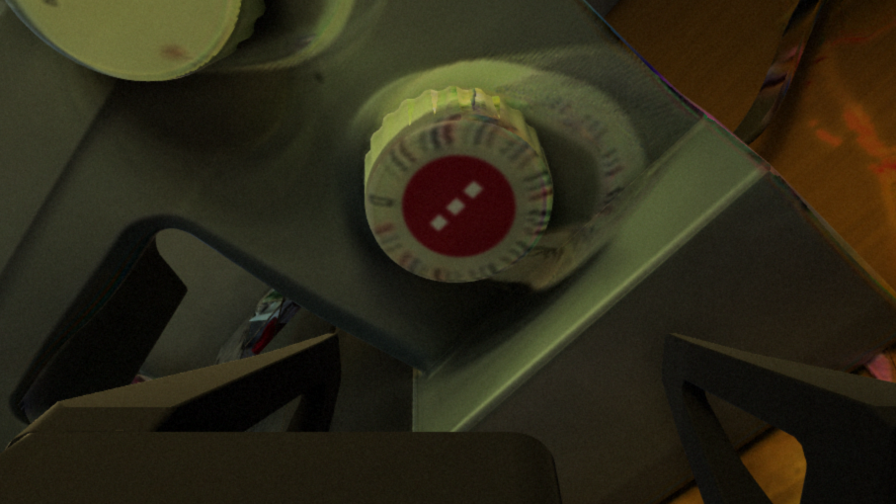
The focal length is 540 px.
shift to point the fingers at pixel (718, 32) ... right by 14.6 cm; up by 9.3 cm
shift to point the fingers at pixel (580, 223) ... right by 2.7 cm; up by 2.6 cm
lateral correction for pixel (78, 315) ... left
